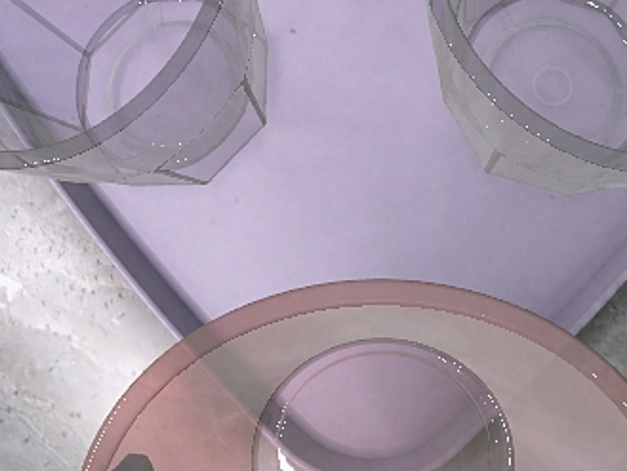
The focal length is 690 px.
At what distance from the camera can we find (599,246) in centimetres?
19.0

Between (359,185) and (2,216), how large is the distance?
121 mm

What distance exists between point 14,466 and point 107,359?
0.05 metres

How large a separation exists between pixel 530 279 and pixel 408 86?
2.66 inches

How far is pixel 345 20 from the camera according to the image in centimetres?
20.6

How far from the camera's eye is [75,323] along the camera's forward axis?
213 millimetres

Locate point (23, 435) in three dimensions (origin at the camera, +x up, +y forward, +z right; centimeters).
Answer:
(-6.9, 21.3, -9.7)

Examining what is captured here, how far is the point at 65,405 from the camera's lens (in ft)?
0.69

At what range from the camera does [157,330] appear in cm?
20.9

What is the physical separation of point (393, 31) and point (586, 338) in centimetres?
11.0

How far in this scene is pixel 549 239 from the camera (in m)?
0.19

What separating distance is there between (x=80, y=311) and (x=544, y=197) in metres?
0.15

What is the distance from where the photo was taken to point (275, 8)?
20.9cm

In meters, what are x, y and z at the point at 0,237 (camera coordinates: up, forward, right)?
(-0.003, 0.219, -0.106)

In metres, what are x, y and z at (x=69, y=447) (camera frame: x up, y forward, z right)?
(-0.070, 0.210, -0.080)

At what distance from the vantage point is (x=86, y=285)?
214 mm

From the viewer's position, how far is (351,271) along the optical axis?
7.84 inches
